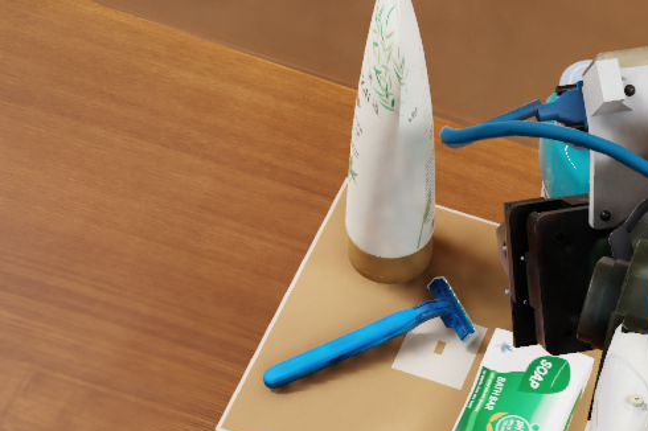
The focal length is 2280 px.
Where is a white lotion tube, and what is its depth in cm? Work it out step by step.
Position in the image: (402, 136)
Opposite edges: (353, 128), (433, 128)
Size in the image = 433 - 353 = 80 px
True size ≈ 4.1 cm
Depth = focal length * true size / size in the image = 2280 * 4.1 / 80 = 116.8 cm
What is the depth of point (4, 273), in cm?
136.5
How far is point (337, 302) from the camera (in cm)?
123.0
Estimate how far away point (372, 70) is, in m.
1.12
